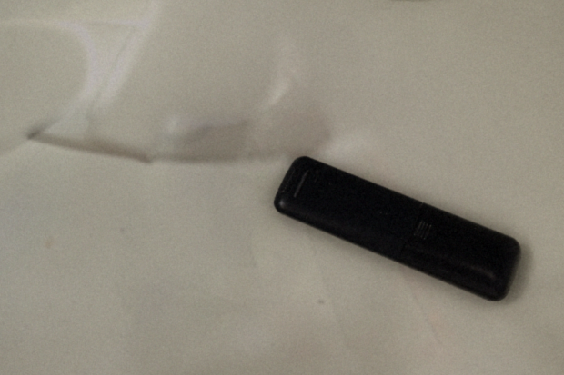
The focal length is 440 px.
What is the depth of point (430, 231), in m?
0.24
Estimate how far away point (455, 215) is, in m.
0.24
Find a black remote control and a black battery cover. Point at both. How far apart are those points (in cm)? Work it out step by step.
Black remote control: at (377, 221), depth ~ 24.2 cm
Black battery cover: at (425, 248), depth ~ 23.6 cm
Gap across the image ~ 2.9 cm
Depth gap = 24.2 - 23.6 = 0.6 cm
Total distance = sqrt(gap across the image**2 + depth gap**2) = sqrt(2.9**2 + 0.6**2) = 3.0 cm
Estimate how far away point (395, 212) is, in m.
0.24
